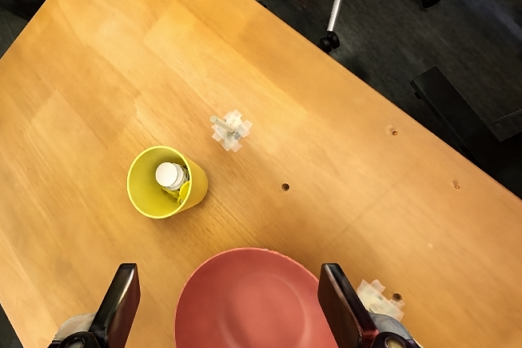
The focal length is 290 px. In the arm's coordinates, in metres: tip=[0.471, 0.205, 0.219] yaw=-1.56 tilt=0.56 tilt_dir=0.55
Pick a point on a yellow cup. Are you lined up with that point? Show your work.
Yellow cup: at (145, 170)
Spot straight below the gripper: (276, 224)
Error right in the picture ≈ -0.143 m
Error up in the picture ≈ 0.063 m
Picture right, in the arm's axes = (cos(yaw), sin(yaw)) = (cos(-1.56), sin(-1.56)) = (0.011, -1.000)
Picture up, in the arm's axes = (-sin(yaw), cos(yaw)) = (1.000, 0.011)
Move = error right × picture right + error up × picture up = -0.143 × (0.011, -1.000) + 0.063 × (1.000, 0.011) = (0.061, 0.144) m
New position = tip + move = (0.471, 0.205) + (0.061, 0.144) = (0.532, 0.349) m
Distance to move = √(0.061² + 0.144²) = 0.156 m
Lined up (within 0.02 m)? 0.156 ≥ 0.02, so no
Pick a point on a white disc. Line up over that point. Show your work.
White disc: at (169, 178)
Spot straight below the gripper: (276, 224)
Error right in the picture ≈ -0.117 m
Error up in the picture ≈ 0.053 m
Picture right, in the arm's axes = (cos(yaw), sin(yaw)) = (cos(-1.56), sin(-1.56)) = (0.011, -1.000)
Picture up, in the arm's axes = (-sin(yaw), cos(yaw)) = (1.000, 0.011)
Move = error right × picture right + error up × picture up = -0.117 × (0.011, -1.000) + 0.053 × (1.000, 0.011) = (0.052, 0.118) m
New position = tip + move = (0.471, 0.205) + (0.052, 0.118) = (0.523, 0.323) m
Distance to move = √(0.052² + 0.118²) = 0.129 m
Lined up already (within 0.02 m)? 0.129 ≥ 0.02, so no
